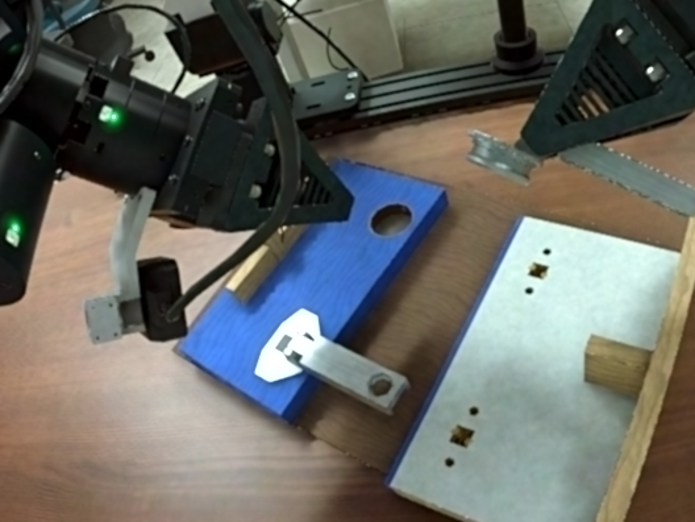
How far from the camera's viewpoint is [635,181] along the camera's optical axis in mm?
237

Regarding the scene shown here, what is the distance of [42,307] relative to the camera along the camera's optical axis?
0.57 metres

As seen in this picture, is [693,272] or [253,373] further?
[253,373]

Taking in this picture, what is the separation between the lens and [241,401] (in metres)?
0.42

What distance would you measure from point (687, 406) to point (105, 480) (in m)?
0.41

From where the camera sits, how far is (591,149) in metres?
0.24

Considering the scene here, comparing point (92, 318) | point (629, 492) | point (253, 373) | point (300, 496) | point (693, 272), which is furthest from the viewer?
point (253, 373)

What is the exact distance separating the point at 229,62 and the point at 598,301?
1.208ft

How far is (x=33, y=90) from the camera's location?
238 mm

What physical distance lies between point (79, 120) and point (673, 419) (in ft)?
1.18

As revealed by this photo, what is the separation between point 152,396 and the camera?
0.45 meters

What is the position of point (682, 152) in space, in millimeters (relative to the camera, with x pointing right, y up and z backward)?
(271, 93, -427)

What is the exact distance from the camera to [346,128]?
57.2 centimetres

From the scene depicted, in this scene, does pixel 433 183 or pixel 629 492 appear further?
pixel 433 183

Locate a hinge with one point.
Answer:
[617,172]

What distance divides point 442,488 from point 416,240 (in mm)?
194

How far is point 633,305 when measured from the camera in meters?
0.34

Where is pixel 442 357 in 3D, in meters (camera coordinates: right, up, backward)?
(0.062, -0.063, -0.381)
